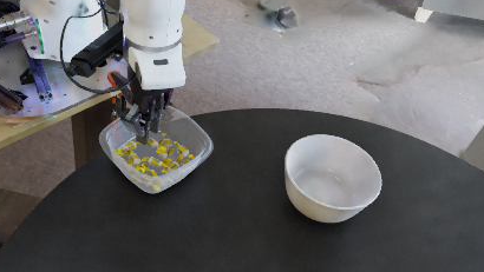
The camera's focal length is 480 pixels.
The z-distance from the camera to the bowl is 84.7 cm.
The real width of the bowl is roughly 16.3 cm.
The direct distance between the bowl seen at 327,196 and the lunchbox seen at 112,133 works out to 39.4 cm.
